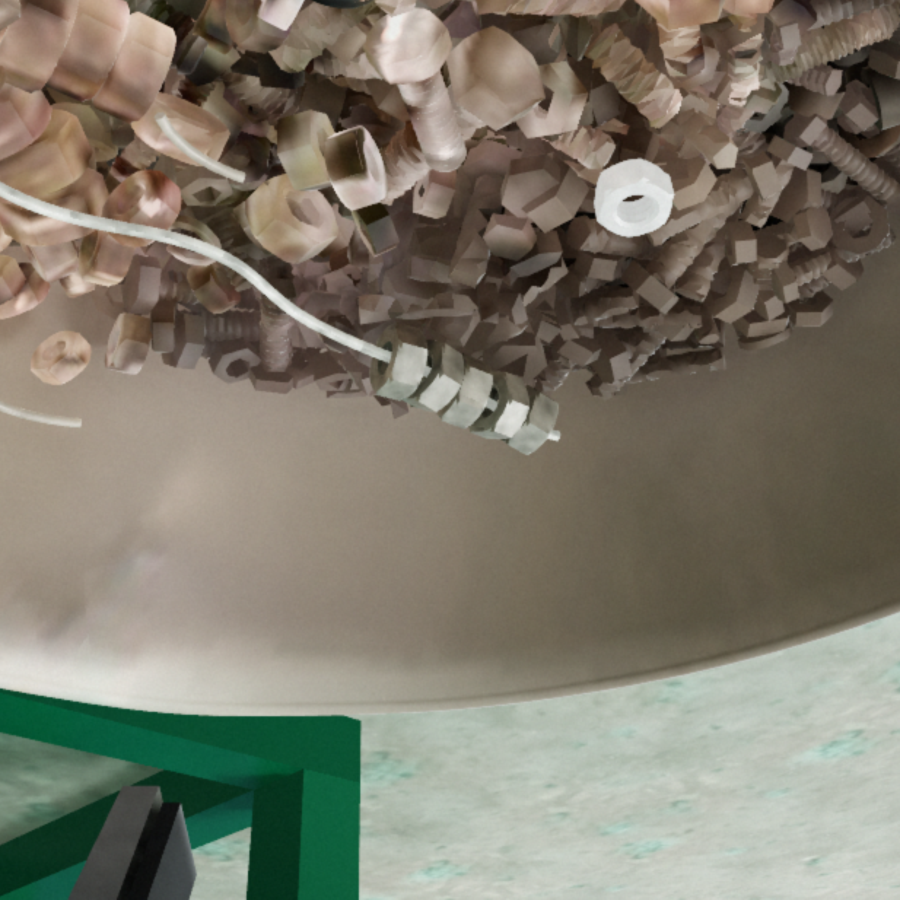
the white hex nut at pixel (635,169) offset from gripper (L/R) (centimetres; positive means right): 1.5
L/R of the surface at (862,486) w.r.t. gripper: right
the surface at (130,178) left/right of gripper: left
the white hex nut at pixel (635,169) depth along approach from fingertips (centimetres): 10.3
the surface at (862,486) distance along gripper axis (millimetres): 143
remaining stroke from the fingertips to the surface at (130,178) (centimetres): 10.8
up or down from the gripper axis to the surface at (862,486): down
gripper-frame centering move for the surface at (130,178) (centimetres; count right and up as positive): (-7.7, 4.0)
